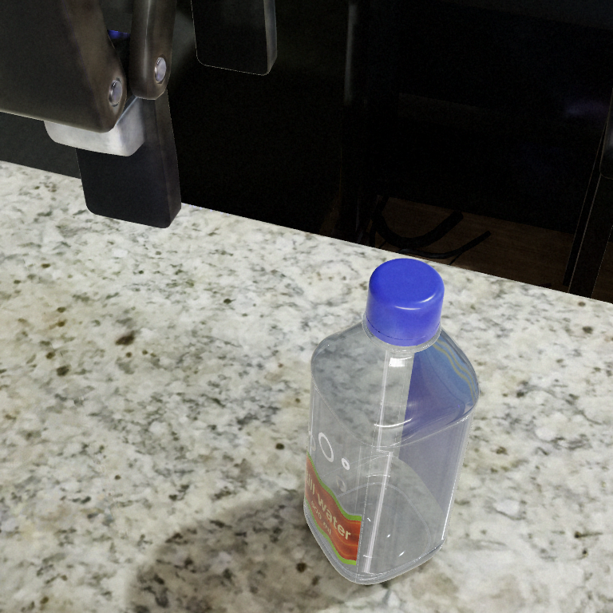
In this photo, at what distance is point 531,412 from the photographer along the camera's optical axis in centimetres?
59.9

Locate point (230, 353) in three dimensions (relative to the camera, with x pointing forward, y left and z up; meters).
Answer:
(0.623, 0.045, -0.028)

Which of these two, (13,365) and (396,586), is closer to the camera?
(396,586)

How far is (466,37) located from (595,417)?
4.744ft

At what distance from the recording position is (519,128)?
215.1cm

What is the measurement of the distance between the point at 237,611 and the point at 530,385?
8.65 inches

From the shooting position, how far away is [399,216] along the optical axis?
2119 mm

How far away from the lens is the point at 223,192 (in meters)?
2.155

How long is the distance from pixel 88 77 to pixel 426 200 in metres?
1.867

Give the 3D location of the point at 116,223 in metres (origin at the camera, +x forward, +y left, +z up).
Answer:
(0.701, 0.127, 0.055)

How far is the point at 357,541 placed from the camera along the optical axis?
1.588 ft

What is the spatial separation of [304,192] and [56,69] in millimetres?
1993

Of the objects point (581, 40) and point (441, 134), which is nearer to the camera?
point (581, 40)

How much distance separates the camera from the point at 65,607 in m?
0.507

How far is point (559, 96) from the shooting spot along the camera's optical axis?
6.433 feet

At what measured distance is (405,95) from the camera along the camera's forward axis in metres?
2.175

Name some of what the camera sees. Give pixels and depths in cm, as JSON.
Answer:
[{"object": "bottle", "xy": [381, 531], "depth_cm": 47.7}]

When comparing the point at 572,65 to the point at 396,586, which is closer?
the point at 396,586
